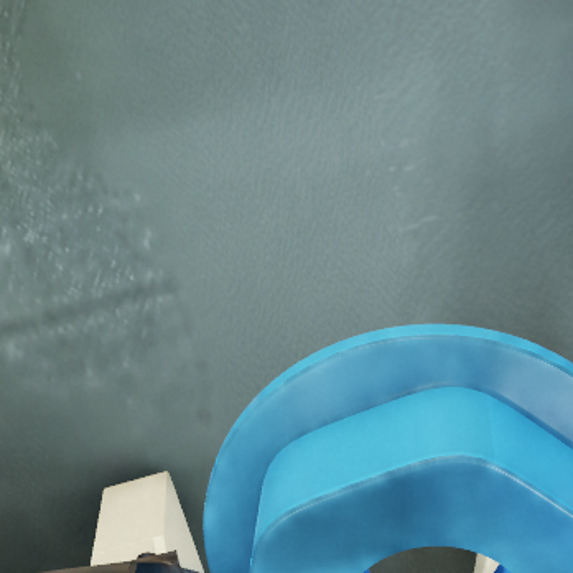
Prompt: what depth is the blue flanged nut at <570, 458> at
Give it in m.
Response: Looks like 0.086 metres.

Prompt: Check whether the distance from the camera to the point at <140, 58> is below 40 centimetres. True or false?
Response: True.

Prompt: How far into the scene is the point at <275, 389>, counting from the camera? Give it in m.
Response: Depth: 0.090 metres.

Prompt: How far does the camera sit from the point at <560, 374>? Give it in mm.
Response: 87 millimetres.

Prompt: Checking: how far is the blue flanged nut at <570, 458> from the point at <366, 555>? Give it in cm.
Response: That's roughly 1.6 centimetres.

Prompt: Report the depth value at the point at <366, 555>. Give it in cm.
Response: Looks like 8.2 centimetres.

